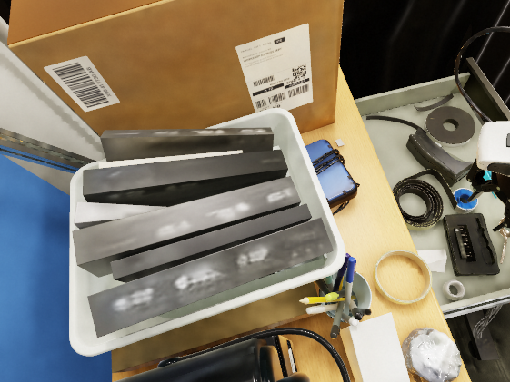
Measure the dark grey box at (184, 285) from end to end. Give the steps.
Actual span ≈ 26.6 cm
Opposite edges: (92, 317), (328, 236)
Span in pixels = √((328 − 92)² + (317 − 236)²) = 250 px
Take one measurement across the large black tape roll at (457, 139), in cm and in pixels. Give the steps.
Actual span ≈ 11.6 cm
Opposite edges: (427, 115), (471, 137)
Span in pixels = √((471 − 427)² + (137 − 115)²) = 49 px
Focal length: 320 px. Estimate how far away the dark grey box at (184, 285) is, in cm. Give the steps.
Depth = focal length × actual span / span in pixels = 320 × 26.6 / 250 = 34.0 cm
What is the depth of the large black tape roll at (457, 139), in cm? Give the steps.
Depth = focal length × actual span / span in pixels = 320 × 11.6 / 49 = 75.8 cm
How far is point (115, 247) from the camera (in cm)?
34.7
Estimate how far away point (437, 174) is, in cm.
72.1
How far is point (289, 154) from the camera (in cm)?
52.6
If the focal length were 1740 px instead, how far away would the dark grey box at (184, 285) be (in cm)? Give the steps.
Depth = focal length × actual span / span in pixels = 1740 × 26.6 / 250 = 185.1 cm
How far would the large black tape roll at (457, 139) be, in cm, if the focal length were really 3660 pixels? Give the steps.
Depth = focal length × actual span / span in pixels = 3660 × 11.6 / 49 = 866.4 cm
